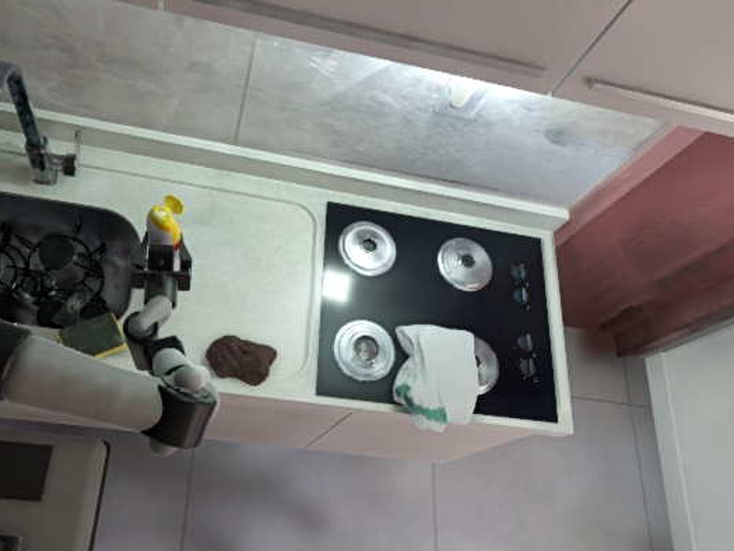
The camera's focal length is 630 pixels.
What distance separates the spot at x=699, y=144 from the camera? A rough figure will do. Write numbers in words. -> one hundred fifty-three centimetres
At what distance from the camera does the black glass stovetop at x=502, y=267 appear? A rough figure will do. Write numbers in words. -> one hundred fifty-seven centimetres
How far does the camera sit from the brown cloth at x=225, y=355? A rough figure will do. Write numbers in words. -> one hundred twenty-six centimetres
Identify the one closer to the camera: the white cloth at x=431, y=382 or the spot at x=139, y=543. -> the white cloth at x=431, y=382
